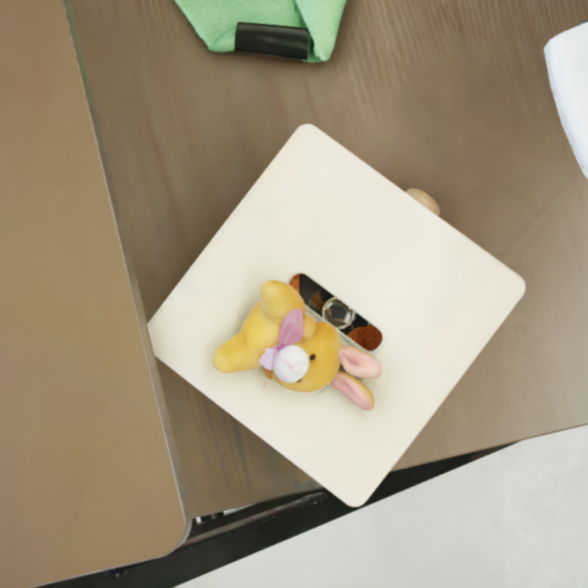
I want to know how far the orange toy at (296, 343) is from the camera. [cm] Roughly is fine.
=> 57
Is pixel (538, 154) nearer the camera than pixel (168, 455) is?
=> no
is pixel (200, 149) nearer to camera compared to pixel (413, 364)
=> no
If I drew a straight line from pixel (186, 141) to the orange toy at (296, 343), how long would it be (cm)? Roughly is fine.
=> 21
